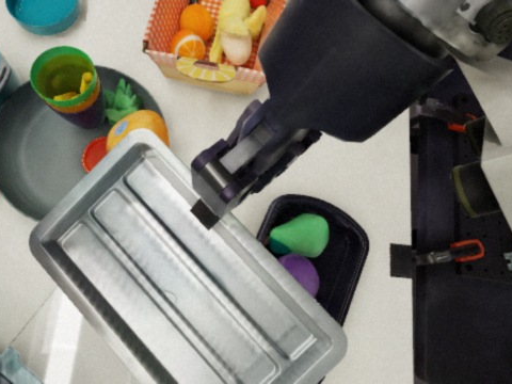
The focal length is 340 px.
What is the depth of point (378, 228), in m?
0.527
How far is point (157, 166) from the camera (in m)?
0.271
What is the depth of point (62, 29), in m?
0.560
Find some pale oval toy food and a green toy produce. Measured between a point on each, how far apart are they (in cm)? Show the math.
Pale oval toy food: pixel (235, 48), depth ≈ 52.3 cm
Green toy produce: pixel (308, 243), depth ≈ 45.7 cm
Difference across the image ≈ 30.2 cm
Depth difference = 52.3 - 45.7 = 6.6 cm
Distance = sqrt(difference across the image^2 + depth difference^2) = sqrt(30.2^2 + 6.6^2) = 30.9 cm
